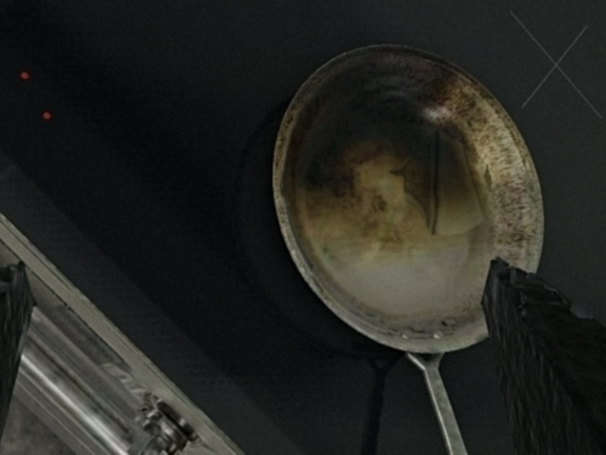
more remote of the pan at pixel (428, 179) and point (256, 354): pan at pixel (428, 179)
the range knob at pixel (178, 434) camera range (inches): 19.8
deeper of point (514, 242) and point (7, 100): point (514, 242)
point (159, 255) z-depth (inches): 18.6
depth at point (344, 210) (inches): 21.0
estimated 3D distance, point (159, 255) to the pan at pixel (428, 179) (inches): 8.1
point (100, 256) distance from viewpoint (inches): 18.0
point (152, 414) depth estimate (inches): 19.9
